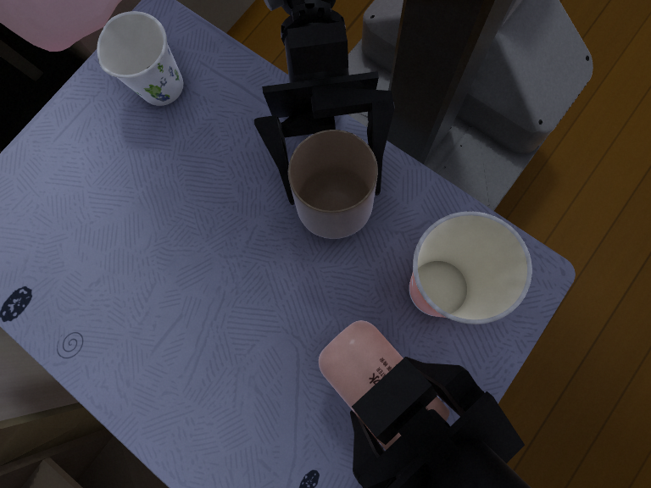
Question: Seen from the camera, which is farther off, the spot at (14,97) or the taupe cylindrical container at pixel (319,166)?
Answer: The spot at (14,97).

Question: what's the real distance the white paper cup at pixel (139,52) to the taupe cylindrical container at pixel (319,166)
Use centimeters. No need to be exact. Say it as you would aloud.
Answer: Twenty-five centimetres.

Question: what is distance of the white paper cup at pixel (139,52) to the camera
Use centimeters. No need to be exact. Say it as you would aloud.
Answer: Fifty-one centimetres.

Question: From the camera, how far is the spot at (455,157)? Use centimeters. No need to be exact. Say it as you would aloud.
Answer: One hundred five centimetres.

